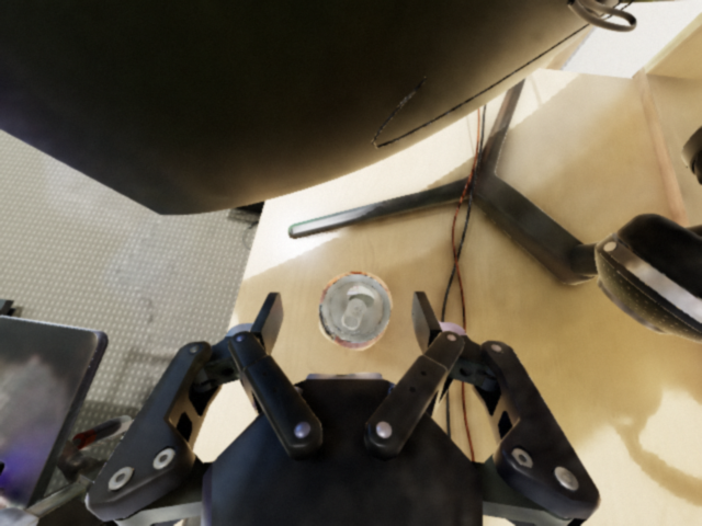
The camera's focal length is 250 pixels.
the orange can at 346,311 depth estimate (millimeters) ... 194
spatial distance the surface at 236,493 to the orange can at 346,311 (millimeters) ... 131
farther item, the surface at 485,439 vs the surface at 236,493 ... surface at 485,439
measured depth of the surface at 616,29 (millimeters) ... 162
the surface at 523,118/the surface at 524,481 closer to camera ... surface at 524,481
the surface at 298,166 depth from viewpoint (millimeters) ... 176
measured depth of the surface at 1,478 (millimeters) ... 277
